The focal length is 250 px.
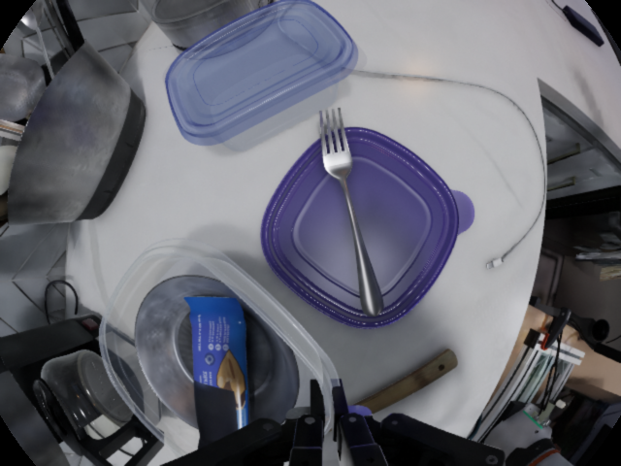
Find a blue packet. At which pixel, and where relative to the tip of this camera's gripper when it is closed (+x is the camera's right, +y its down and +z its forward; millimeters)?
(215, 364), offset (-76, -7, 16)

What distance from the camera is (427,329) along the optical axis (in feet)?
0.699

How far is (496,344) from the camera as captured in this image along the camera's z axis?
204 millimetres

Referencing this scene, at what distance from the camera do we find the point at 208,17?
0.176 m

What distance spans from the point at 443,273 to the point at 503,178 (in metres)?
0.128

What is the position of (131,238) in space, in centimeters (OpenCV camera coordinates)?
(-21.4, 0.6, 24.4)

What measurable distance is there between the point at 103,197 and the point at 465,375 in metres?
0.469

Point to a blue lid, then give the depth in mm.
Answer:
(226, 75), 165 mm

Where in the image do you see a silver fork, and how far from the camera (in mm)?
[369, 286], 212 mm

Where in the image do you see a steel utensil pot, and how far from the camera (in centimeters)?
(106,125), 18.0 centimeters

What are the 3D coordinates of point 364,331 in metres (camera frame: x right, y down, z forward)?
(0.051, 0.093, 0.219)

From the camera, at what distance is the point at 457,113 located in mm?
215

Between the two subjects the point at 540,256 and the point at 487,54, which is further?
the point at 540,256

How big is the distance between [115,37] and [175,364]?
1.504ft

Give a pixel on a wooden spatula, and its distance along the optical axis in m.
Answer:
[426, 376], 0.203 m

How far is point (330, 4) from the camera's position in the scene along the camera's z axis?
231 millimetres

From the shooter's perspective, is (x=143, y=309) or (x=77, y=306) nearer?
(x=143, y=309)

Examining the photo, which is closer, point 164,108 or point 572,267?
point 164,108

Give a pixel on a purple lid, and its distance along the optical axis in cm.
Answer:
(420, 248), 21.4 cm

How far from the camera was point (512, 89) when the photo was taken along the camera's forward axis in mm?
208

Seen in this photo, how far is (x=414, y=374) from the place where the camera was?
205mm

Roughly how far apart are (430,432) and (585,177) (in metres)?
0.787

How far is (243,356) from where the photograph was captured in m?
0.152
